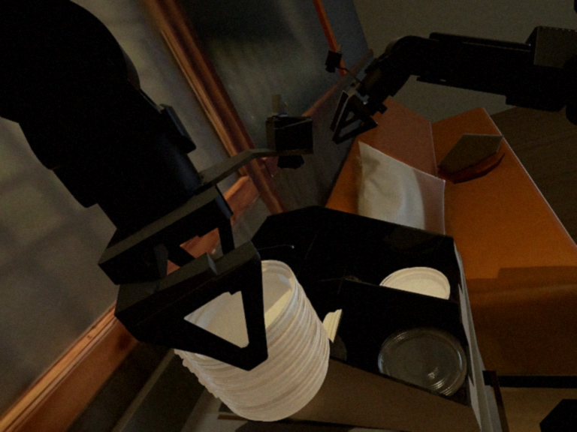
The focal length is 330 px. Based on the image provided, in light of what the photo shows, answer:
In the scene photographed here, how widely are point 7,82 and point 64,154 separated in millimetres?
33

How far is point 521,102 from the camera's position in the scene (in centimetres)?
54.2

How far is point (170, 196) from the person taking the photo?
174mm

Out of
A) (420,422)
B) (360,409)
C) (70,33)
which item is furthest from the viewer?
(360,409)

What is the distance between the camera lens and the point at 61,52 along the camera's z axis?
0.136 meters

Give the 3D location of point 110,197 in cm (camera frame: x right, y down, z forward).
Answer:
(-9.2, -0.9, 16.8)

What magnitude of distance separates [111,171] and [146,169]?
1.6 centimetres

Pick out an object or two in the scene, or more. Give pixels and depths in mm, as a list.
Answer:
- drawer [493,379]: 411 mm

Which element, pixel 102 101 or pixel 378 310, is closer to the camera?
pixel 102 101

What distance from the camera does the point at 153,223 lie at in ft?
0.563

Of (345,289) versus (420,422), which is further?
(345,289)

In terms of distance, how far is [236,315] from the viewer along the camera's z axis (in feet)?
0.820

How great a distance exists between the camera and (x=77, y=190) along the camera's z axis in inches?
6.72

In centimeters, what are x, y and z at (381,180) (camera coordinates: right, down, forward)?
(28.6, -11.0, 101.0)

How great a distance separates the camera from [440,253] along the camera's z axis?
48.7cm

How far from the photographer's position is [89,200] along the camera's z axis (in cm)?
18.0

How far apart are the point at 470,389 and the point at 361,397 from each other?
0.098 m

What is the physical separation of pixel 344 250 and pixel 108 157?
43.4 cm
